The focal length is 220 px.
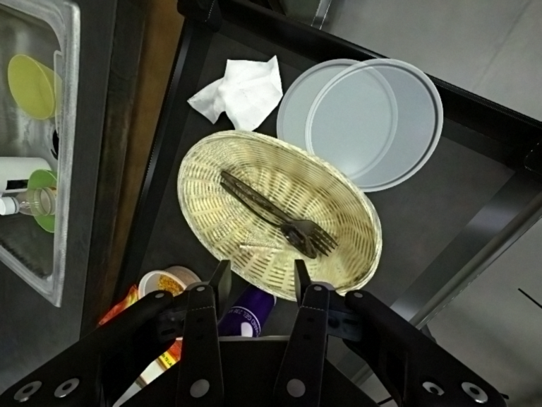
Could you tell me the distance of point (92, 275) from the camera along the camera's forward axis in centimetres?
41.2

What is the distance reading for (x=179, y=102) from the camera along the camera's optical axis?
0.30m

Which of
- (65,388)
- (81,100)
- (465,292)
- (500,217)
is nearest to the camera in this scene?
(65,388)

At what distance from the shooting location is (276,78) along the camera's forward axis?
24.1 centimetres

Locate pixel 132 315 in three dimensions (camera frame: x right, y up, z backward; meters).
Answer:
(-0.058, -0.047, -0.091)

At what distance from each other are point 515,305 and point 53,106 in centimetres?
166.0

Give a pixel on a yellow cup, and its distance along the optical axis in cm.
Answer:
[40, 82], 50.8 cm

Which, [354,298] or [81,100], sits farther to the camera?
[81,100]

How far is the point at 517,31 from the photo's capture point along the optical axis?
2.420 ft

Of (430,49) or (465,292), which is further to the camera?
(465,292)

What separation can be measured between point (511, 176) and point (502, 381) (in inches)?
54.25

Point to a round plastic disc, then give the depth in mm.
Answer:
[394, 116], 200 mm

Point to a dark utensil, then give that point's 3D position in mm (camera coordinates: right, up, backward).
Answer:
[298,234], at (33, -39, -267)

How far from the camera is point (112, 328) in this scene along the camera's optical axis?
0.08m

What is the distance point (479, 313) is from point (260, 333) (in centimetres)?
113.6

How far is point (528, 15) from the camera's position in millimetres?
722

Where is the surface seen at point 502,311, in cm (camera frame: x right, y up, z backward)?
(97.3, -45.5, -91.2)

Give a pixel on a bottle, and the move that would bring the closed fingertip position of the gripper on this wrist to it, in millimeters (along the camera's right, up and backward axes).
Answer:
[38, 200], offset (-469, 56, -284)

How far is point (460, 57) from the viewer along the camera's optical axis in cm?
80.0

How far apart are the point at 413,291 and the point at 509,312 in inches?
43.95

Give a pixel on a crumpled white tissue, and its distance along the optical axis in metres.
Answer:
(241, 103), 0.253 metres

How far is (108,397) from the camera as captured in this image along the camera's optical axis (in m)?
0.08
